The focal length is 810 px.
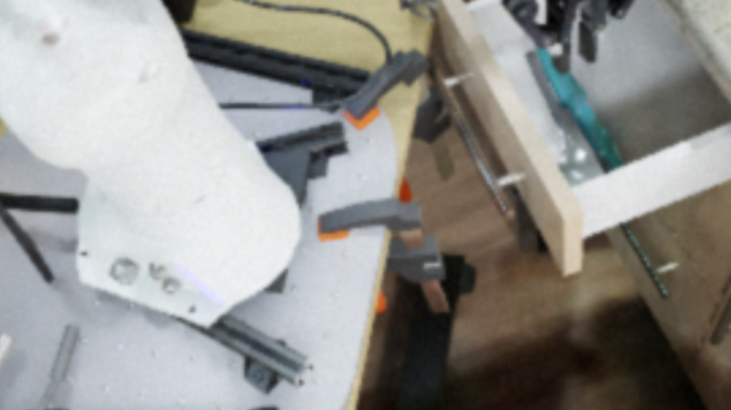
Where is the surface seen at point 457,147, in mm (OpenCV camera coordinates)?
(183, -115, 1728)

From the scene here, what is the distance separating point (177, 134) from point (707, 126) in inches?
21.23

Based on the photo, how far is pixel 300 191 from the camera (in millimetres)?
755

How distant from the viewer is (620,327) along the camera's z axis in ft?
4.894

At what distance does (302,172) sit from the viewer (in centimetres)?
76.3

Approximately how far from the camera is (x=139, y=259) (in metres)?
0.678

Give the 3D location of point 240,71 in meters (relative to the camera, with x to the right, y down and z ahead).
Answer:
(-0.136, -0.140, 0.862)

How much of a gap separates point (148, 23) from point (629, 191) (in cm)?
50.4

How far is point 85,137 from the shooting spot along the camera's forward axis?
39.5cm

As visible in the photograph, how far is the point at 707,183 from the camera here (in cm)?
80.4

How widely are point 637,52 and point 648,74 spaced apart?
0.096 feet

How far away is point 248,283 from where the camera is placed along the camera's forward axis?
27.71 inches

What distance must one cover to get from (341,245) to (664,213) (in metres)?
0.554

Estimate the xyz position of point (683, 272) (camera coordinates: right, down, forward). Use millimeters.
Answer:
(420, 94, 1148)

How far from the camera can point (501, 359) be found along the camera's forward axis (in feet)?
4.945

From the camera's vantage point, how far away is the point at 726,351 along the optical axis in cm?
110.6
